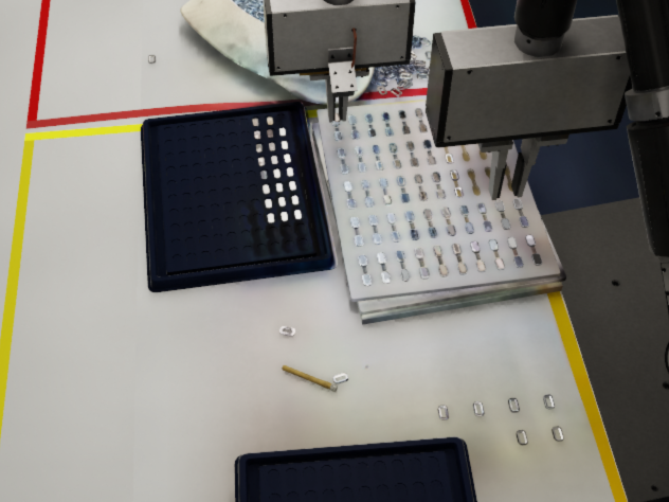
So how far away from us is the spot at (43, 351) in this picture?
=> 98.1 centimeters
Please tell me the depth of the dark slotted tray seen at (196, 183) as seen from the camera.
=> 110.7 centimeters
What distance is the flat rectangular slab seen at (437, 304) from the camera at?
=> 100.2 centimeters
Is the spot at (639, 366) located more distant from the camera compared to the spot at (78, 335)? Write 1 for yes and 0 for no.
=> 1
